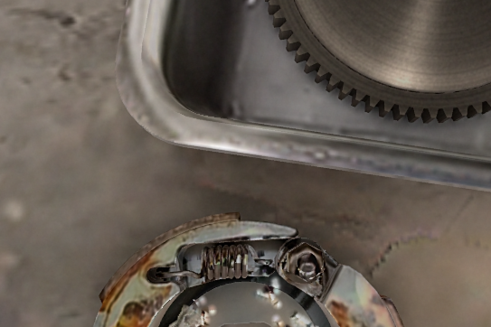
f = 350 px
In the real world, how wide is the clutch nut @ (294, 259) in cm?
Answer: Around 1.4 centimetres.
